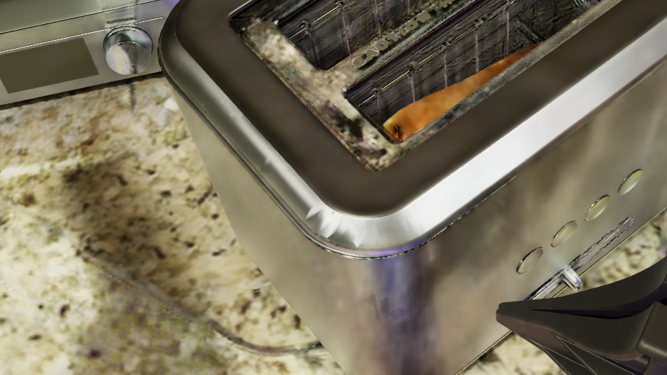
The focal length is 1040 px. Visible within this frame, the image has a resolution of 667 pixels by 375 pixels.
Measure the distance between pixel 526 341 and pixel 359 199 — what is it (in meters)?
0.215

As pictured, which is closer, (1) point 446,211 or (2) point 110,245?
(1) point 446,211

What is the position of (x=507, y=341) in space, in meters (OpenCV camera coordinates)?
(0.101, 0.089, 0.601)

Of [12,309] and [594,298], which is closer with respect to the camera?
[594,298]

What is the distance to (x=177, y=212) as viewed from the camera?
0.677 m

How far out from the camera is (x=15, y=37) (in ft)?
2.224

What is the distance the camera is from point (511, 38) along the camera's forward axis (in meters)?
0.550

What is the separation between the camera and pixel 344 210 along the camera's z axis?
1.403ft

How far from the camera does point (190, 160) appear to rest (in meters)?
0.697

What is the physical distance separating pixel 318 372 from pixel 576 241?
0.554ft

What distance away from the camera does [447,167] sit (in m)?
0.432

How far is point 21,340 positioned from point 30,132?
6.23 inches

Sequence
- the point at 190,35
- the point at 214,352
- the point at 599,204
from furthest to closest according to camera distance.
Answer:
1. the point at 214,352
2. the point at 599,204
3. the point at 190,35

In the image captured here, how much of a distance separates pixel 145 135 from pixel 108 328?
0.469 ft

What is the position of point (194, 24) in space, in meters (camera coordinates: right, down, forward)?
(-0.066, -0.077, 0.492)

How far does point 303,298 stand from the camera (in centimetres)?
54.8

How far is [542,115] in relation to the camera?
0.442 metres

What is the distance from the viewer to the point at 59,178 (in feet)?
2.308

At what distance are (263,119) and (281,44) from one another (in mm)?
53

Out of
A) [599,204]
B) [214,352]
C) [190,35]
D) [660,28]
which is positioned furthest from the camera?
[214,352]

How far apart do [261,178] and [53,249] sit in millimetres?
270

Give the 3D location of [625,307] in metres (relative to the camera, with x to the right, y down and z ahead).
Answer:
(0.123, 0.051, 0.438)

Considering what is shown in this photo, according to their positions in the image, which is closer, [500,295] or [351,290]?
[351,290]
